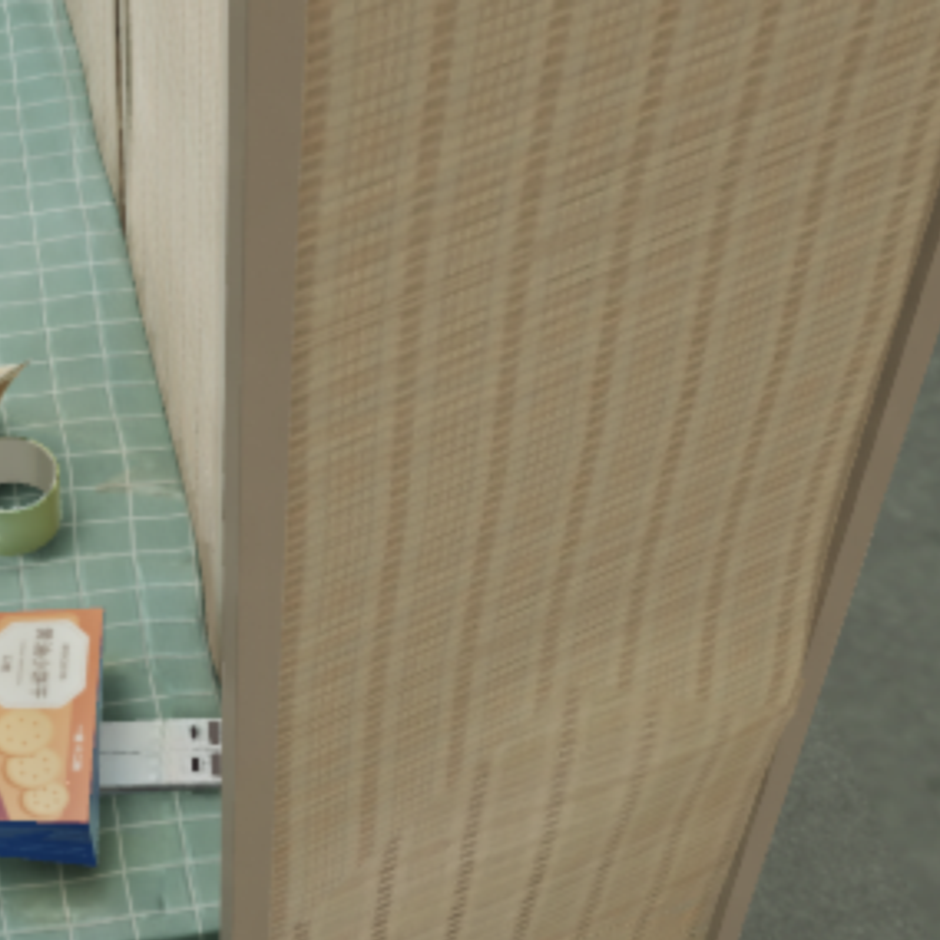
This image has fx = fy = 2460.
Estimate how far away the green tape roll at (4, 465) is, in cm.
210.6
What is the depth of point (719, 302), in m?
1.34
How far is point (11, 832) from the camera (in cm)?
178.8
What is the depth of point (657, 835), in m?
1.78
